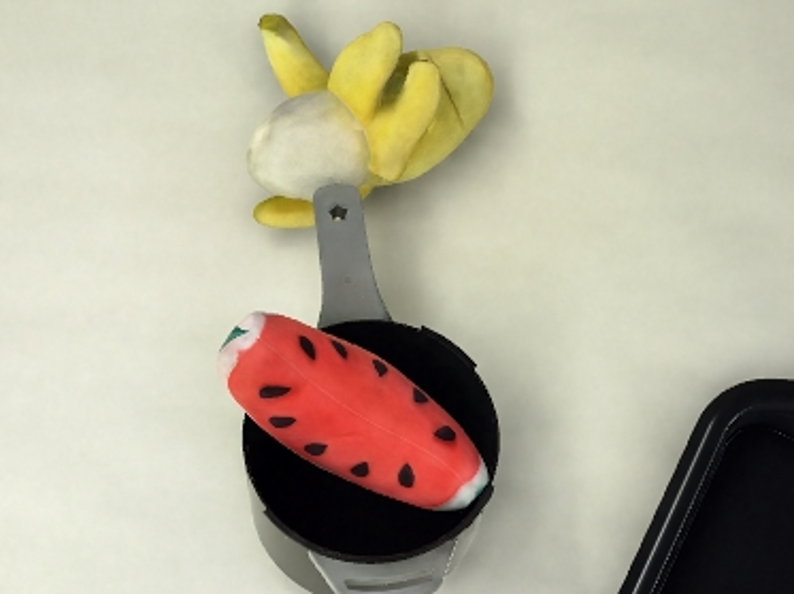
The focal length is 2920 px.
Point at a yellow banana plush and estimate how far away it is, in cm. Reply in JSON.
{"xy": [331, 130], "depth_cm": 133.7}
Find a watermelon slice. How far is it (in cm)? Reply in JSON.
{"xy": [350, 435], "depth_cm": 126.3}
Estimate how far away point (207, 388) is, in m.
1.373
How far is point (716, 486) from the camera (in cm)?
136.3
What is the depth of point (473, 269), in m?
1.389
